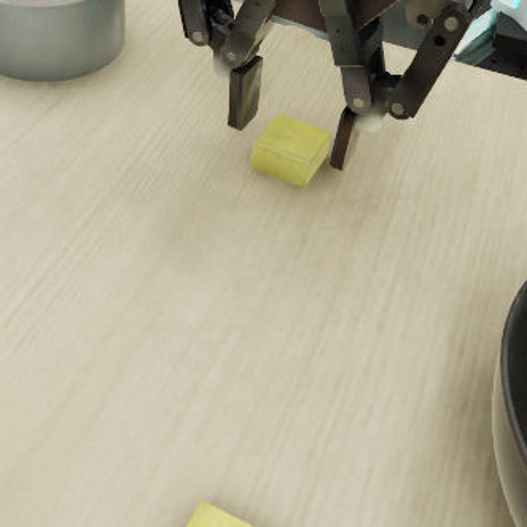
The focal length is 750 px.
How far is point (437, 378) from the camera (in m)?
0.310
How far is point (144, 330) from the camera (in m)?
0.315
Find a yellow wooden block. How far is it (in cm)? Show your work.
Pixel: (301, 145)
Edges: (259, 136), (323, 162)
Span in the image = √((323 − 259)² + (162 − 136)²) = 69 px
Actual span ≈ 3.8 cm
Distance from the camera = focal length × actual span ÷ span in the image = 750 × 3.8 ÷ 69 = 41.3 cm
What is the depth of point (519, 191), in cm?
40.0
